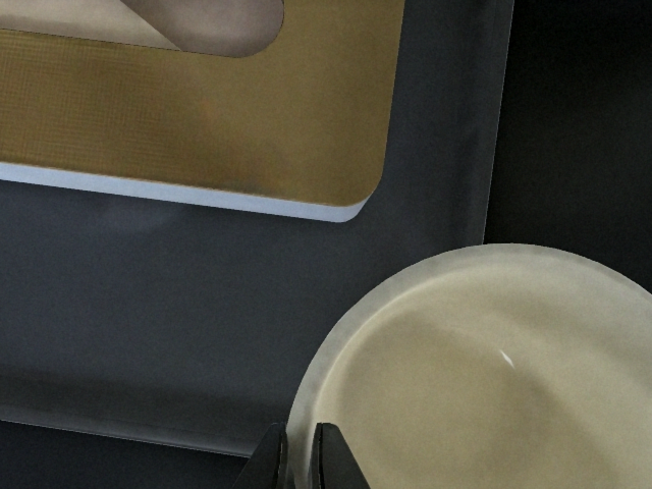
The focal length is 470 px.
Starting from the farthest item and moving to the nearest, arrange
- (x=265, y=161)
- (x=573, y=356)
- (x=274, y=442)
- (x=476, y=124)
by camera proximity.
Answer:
1. (x=476, y=124)
2. (x=265, y=161)
3. (x=573, y=356)
4. (x=274, y=442)

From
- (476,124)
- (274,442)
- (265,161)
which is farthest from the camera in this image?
(476,124)

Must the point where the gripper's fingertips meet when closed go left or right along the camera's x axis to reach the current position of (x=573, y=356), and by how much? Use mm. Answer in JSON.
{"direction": "right", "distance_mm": 72}

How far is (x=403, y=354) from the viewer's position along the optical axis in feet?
0.482

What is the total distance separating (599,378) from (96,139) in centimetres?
16.8

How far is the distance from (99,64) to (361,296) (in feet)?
0.513

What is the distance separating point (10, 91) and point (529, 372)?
193mm

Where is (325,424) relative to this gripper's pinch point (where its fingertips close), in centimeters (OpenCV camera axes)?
(0.5, -0.6, -0.2)

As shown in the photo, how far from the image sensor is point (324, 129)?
0.515 ft

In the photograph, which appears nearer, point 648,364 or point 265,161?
point 648,364

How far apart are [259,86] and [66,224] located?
0.506ft

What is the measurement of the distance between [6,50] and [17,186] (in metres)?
0.113

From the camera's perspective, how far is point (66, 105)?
15.9 centimetres

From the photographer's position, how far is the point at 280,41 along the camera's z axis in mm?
158

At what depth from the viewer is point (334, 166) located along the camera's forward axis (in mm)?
156

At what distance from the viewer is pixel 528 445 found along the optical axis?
0.143 m

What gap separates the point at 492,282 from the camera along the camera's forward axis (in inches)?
4.52

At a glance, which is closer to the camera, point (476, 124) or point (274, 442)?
point (274, 442)

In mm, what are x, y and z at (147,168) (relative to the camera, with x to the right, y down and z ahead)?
(-60, -25, 157)

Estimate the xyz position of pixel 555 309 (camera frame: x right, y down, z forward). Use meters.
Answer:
(0.057, 0.016, 0.117)

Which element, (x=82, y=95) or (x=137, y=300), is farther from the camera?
(x=137, y=300)

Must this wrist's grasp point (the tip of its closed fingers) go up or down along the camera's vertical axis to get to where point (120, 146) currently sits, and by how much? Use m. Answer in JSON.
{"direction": "up", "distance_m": 0.075}

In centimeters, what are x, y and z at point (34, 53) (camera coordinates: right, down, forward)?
(-9.9, -6.5, 16.0)

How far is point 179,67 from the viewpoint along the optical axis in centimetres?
15.9

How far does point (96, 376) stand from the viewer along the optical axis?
247mm

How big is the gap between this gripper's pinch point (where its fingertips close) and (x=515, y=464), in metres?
0.084

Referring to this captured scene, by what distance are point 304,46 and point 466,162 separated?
0.373 feet
